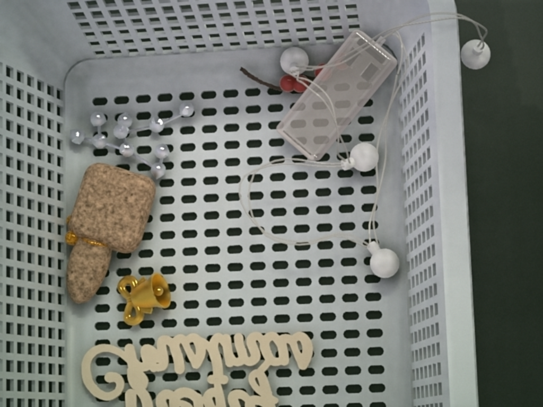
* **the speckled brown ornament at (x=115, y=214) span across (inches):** 1.7
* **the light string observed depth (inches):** 32.9
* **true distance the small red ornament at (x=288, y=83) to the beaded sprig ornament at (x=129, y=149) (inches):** 4.0
